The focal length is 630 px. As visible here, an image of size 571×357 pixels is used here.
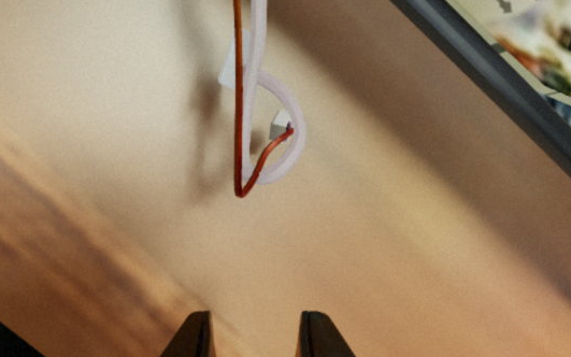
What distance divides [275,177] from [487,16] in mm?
81

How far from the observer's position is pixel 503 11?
0.168m

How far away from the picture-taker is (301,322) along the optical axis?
0.311ft

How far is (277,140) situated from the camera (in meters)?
0.139

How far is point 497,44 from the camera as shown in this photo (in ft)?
0.555

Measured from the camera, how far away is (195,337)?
8.9 cm

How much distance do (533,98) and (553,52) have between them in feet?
0.130

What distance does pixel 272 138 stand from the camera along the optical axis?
0.501 feet

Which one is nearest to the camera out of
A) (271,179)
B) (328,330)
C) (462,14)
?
(328,330)

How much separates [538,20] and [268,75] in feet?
0.268

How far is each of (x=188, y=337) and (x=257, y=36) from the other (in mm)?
66

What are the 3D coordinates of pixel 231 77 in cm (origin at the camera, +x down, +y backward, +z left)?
(-2.2, -14.1, 1.2)

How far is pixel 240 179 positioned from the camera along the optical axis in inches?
4.55

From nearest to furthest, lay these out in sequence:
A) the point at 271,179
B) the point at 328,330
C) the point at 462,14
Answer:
the point at 328,330 → the point at 271,179 → the point at 462,14

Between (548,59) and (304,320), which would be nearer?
(304,320)

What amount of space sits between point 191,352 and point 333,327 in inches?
0.86

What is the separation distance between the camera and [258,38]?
129 millimetres

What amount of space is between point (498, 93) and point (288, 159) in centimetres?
4.8

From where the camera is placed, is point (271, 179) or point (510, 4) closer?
point (271, 179)

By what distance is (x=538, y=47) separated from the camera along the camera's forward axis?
170 millimetres

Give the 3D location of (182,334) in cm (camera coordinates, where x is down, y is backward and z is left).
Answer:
(2.2, -9.0, 1.5)

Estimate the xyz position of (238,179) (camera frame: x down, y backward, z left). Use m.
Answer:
(0.000, -0.115, 0.009)

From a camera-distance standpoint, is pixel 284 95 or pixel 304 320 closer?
pixel 304 320
